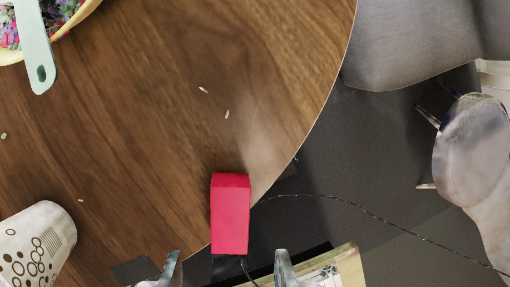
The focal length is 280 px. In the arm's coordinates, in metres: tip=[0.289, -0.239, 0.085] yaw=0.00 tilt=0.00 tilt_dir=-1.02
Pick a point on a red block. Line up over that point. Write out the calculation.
Red block: pixel (233, 195)
Spot straight below the gripper: (228, 224)
Error right in the image: about 0.004 m
Error up in the image: about 0.024 m
Image right, in the arm's axes = (cos(yaw), sin(yaw)) = (cos(0.00), sin(0.00)) = (1.000, 0.000)
Image up, in the arm's axes = (-sin(yaw), cos(yaw)) = (0.000, 1.000)
Move = error right * image right + error up * image up = 0.004 * (1.000, 0.000) + 0.024 * (0.000, 1.000) = (0.004, 0.024) m
New position = tip + move = (0.289, -0.239) + (0.004, 0.024) = (0.293, -0.215) m
Length of the move = sqrt(0.004^2 + 0.024^2) = 0.024 m
Lined up before the move (within 0.02 m)? 0.024 >= 0.02, so no
